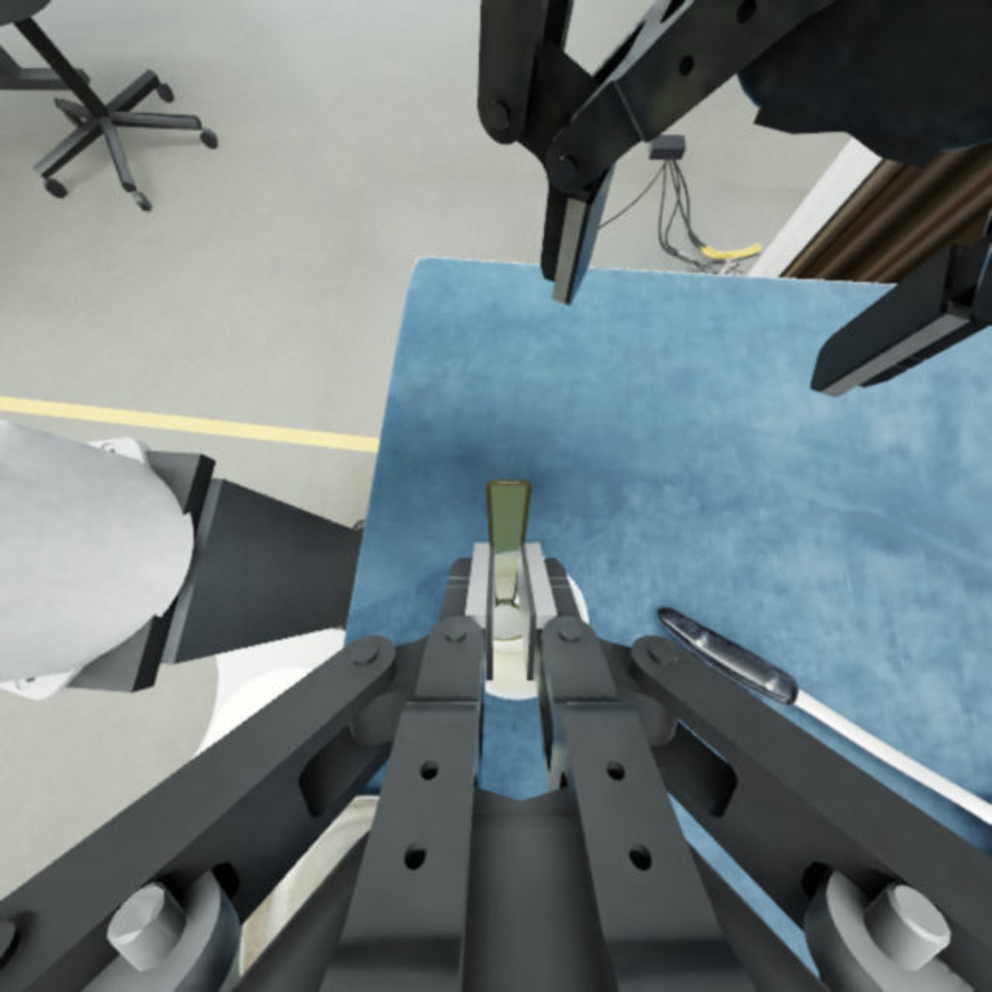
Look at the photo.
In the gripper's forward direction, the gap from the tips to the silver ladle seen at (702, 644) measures 7.9cm.
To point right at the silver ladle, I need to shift 13.1cm to the right and 10.9cm down.
